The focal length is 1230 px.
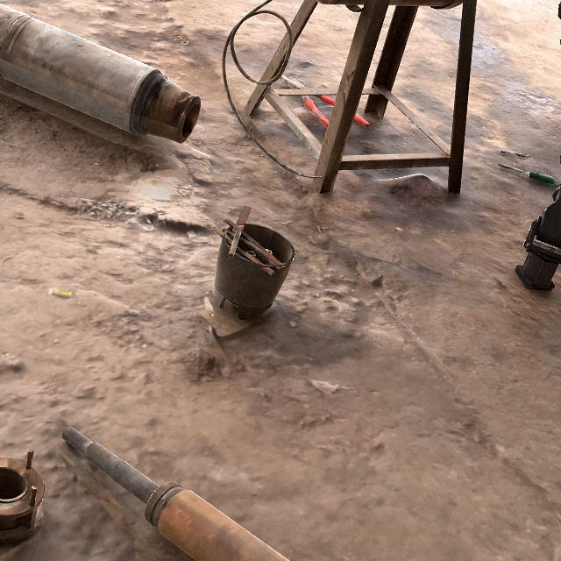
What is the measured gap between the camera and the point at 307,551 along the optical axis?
1.734 m

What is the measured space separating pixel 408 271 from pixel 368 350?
0.972ft

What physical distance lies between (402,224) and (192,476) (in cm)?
90.6

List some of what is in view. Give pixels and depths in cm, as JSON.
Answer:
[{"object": "stand", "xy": [335, 150], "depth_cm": 247.8}, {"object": "dark looped cable", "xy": [288, 53], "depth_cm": 246.3}, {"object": "orange shaft", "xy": [176, 512], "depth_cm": 164.4}, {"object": "long grey pump pipe", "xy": [147, 95], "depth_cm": 241.5}]

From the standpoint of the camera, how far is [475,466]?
196.7cm

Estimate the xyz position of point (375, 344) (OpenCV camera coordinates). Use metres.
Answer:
(0.168, 0.114, 2.164)

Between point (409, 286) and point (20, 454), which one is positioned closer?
point (20, 454)

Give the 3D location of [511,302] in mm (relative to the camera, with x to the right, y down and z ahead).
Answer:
(450, 44, 2391)

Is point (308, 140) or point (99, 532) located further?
point (308, 140)

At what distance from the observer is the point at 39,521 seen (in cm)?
163.0

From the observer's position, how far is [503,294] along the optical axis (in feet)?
7.905

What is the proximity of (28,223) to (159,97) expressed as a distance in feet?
1.345

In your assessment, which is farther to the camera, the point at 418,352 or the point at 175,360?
the point at 418,352

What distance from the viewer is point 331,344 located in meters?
2.135

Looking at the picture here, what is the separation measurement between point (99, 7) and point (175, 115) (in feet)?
2.287

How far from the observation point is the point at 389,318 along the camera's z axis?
2.250 meters

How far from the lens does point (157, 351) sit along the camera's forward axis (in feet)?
6.558

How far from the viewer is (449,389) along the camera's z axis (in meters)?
2.107
